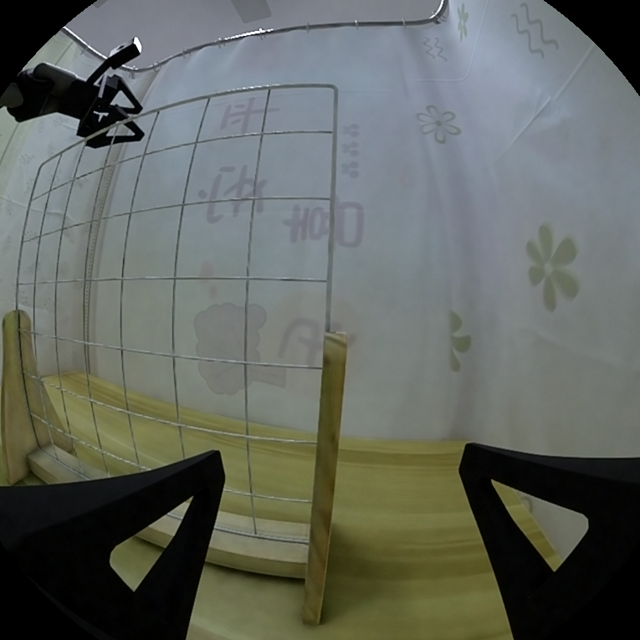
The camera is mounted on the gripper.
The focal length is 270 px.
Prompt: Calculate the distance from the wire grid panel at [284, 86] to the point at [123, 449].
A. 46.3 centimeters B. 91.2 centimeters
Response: A

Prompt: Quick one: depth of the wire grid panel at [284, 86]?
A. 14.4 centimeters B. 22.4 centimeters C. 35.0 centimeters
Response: A

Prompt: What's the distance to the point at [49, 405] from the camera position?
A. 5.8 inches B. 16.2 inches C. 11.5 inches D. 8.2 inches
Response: D

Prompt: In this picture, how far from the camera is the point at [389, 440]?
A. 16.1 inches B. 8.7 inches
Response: A

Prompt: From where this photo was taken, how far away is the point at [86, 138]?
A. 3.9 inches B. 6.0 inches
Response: B

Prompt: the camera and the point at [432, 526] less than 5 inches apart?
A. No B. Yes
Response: A

